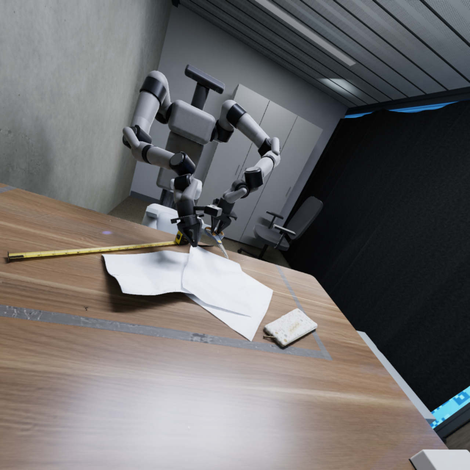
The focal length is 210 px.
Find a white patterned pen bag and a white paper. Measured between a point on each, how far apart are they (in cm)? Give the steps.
White patterned pen bag: pixel (297, 325), depth ≈ 62.3 cm
White paper: pixel (213, 282), depth ≈ 65.7 cm
Gap across the image ≈ 28.3 cm
Depth gap = 65.7 - 62.3 = 3.4 cm
Distance = √(gap across the image² + depth gap²) = √(28.3² + 3.4²) = 28.5 cm
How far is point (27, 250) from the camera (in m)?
0.49
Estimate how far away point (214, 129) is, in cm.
99.0
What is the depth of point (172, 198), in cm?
123.8
